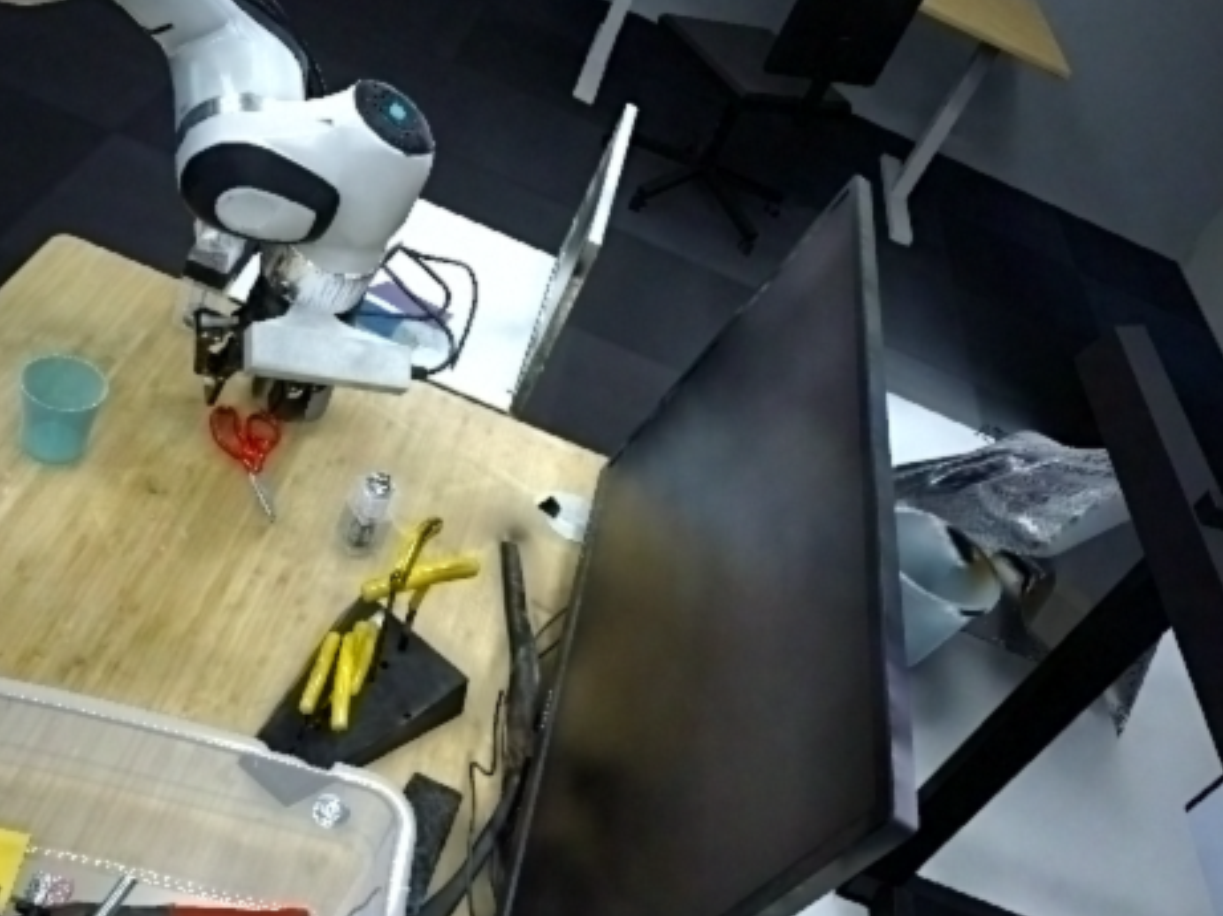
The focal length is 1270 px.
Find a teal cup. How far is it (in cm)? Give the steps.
Location: (46, 412)
Edges: (63, 355), (63, 464)
Span in the image = 464 - 355 = 109 px
Real span ≈ 10.2 cm
Depth = focal length · real span / span in the image = 1270 · 10.2 / 109 = 118.8 cm
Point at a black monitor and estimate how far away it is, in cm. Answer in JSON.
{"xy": [709, 534], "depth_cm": 98.3}
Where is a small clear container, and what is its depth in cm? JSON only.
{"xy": [378, 500], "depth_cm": 121.0}
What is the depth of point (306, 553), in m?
1.235
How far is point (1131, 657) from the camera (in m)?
0.870
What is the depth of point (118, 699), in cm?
104.0
